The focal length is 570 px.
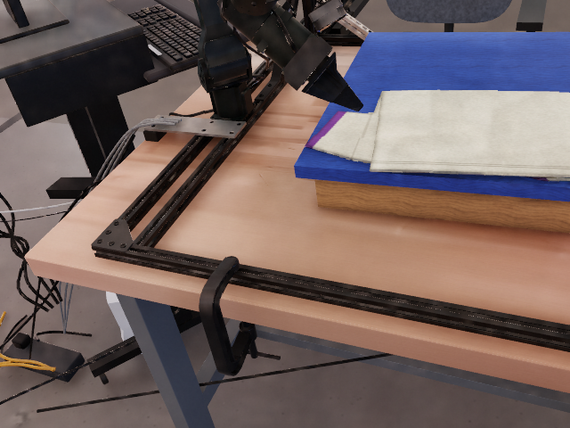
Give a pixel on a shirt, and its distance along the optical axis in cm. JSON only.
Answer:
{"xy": [484, 117], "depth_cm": 78.6}

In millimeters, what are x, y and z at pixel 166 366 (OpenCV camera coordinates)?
(-222, 285, 1067)

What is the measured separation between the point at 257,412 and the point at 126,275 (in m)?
0.909

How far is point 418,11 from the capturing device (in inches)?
81.33

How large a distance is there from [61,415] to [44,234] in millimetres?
925

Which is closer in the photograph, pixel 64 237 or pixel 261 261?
pixel 261 261

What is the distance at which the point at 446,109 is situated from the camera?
2.677ft

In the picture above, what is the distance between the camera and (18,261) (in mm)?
2200

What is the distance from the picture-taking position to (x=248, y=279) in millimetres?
706

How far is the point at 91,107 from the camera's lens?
1.256 metres

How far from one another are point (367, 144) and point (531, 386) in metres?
0.706

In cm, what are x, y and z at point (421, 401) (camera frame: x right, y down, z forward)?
(36.0, 49.4, 150.4)

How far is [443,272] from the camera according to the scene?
0.694 metres

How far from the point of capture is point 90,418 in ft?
5.236

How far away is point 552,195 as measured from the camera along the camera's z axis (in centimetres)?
67.1

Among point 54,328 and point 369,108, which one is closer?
point 369,108

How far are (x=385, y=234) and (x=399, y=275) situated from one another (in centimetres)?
7.9

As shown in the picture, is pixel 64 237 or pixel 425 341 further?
pixel 64 237
